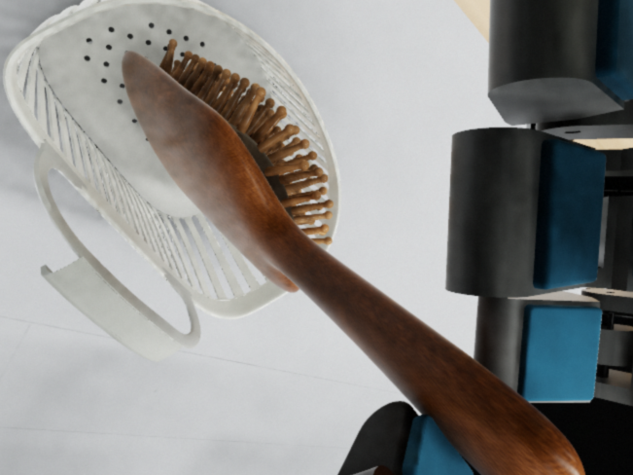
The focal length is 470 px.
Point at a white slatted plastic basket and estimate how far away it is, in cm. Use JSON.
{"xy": [86, 98], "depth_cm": 22.6}
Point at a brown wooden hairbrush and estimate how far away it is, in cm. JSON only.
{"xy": [219, 180], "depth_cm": 15.2}
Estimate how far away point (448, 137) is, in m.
0.345
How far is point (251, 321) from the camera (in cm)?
36.3
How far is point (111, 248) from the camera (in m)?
0.280
